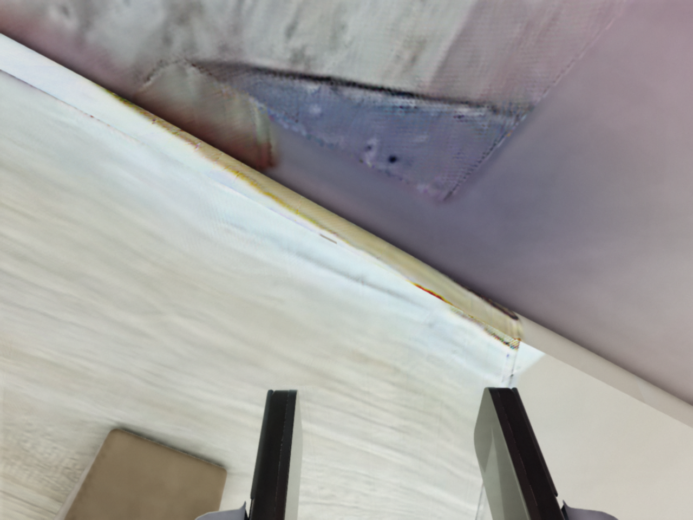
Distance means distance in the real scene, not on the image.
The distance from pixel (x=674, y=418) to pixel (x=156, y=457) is 20 centimetres.
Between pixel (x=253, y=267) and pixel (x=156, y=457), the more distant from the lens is pixel (x=156, y=457).
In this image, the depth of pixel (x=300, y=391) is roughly 16 centimetres.
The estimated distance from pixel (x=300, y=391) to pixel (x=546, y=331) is 9 centimetres.
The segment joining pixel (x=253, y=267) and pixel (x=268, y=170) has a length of 3 centimetres.
